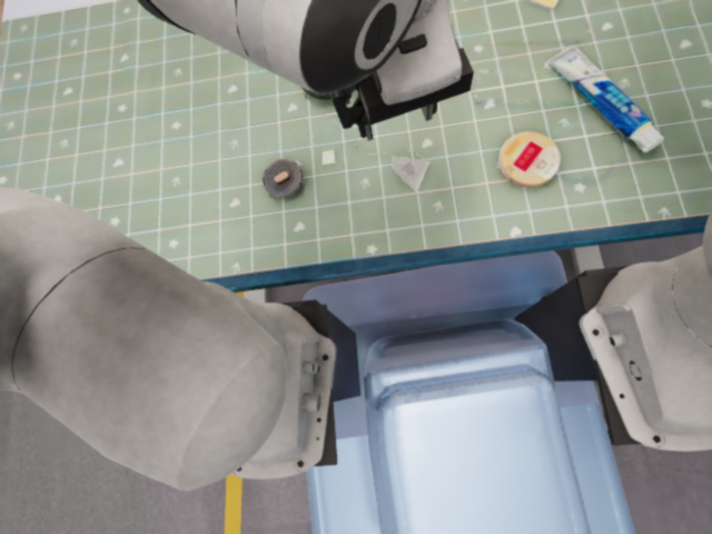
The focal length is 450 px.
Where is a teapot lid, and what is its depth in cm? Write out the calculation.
Location: (287, 170)
Edge pixels: (262, 178), (302, 178)
Apparent span = 302 - 262 = 40 px
Physical span ≈ 6.0 cm
Distance = focal length × physical span / apparent span = 450 × 6.0 / 40 = 67.5 cm
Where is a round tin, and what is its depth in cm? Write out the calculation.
Location: (523, 150)
Edge pixels: (502, 146), (556, 172)
Apparent span = √((556 - 502)² + (172 - 146)²) = 60 px
Physical span ≈ 8.0 cm
Distance = focal length × physical span / apparent span = 450 × 8.0 / 60 = 60.0 cm
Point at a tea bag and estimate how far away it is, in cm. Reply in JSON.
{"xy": [412, 176], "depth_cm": 63.6}
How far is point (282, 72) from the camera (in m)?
0.274
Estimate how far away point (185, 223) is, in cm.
67.5
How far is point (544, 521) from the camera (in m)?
0.493
